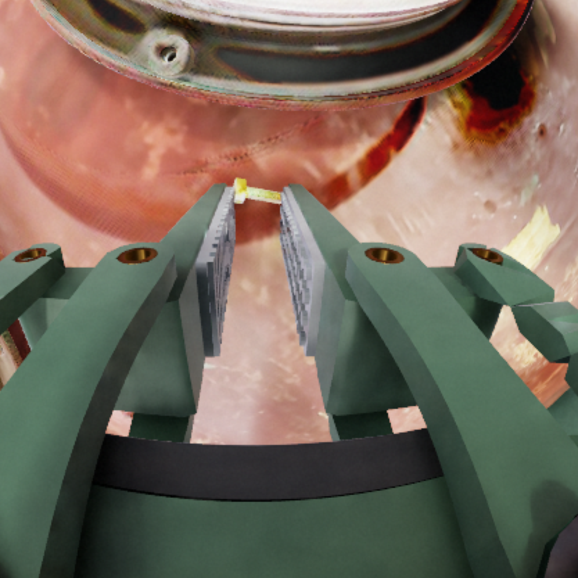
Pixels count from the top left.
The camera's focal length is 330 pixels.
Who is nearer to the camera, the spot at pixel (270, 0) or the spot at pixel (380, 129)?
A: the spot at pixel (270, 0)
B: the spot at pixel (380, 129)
A
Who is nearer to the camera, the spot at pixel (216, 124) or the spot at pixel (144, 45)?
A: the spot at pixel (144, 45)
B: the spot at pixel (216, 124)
A
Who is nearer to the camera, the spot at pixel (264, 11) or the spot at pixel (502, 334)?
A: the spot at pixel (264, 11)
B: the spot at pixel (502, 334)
A
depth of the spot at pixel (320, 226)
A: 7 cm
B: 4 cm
A
